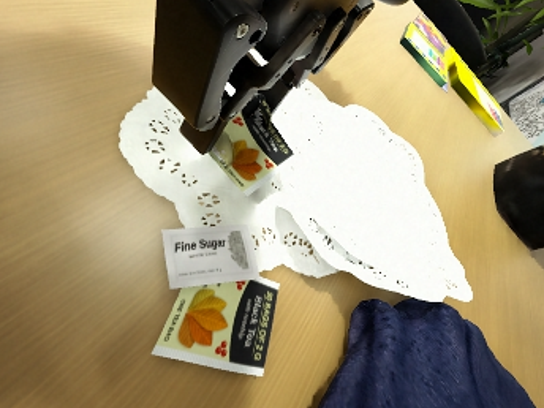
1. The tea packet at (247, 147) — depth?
It's about 196mm away.
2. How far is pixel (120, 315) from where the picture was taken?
It's roughly 162mm from the lens.
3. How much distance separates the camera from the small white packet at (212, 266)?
Estimated at 187mm.
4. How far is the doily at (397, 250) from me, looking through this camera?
Approximately 265mm.
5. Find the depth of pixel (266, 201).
231mm.
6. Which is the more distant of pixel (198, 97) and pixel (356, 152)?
I'd go with pixel (356, 152).
